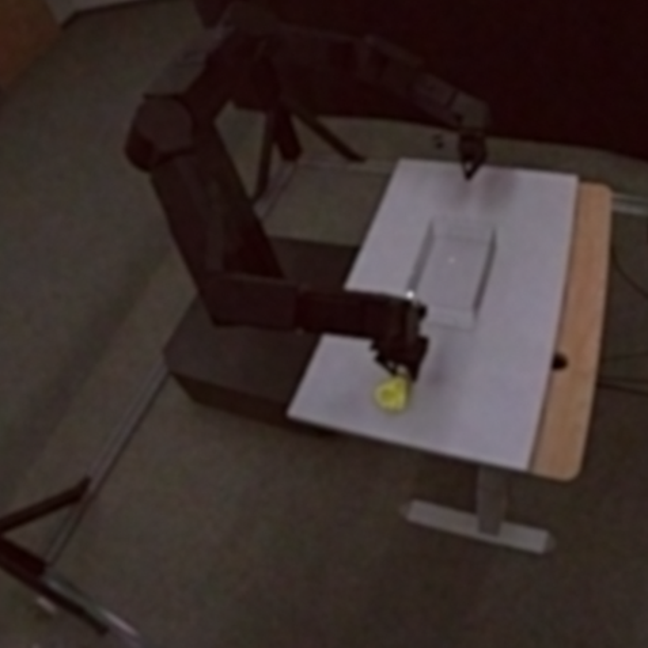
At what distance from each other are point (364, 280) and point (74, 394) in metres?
1.377

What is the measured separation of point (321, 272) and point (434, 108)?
2.324 feet

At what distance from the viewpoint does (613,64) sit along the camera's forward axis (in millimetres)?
1997

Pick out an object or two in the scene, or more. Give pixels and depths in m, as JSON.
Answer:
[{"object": "clear plastic bin", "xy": [446, 288], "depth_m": 1.270}]

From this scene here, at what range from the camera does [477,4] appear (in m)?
2.051

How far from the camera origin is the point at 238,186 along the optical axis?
5.165ft

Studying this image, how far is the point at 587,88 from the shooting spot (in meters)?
2.124

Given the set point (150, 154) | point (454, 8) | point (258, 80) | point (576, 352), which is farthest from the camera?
point (258, 80)

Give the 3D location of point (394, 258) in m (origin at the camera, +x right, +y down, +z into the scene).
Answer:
(0.169, -0.153, 1.453)

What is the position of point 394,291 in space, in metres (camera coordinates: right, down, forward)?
(0.161, -0.073, 1.396)

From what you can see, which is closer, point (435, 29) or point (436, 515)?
point (436, 515)

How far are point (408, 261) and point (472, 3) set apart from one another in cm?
127.1

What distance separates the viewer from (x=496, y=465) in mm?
1108

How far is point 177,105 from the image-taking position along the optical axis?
111.5cm

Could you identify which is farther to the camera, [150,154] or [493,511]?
[493,511]

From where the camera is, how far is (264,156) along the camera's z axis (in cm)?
255.9

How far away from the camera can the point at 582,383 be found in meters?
1.170

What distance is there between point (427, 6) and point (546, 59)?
0.509m
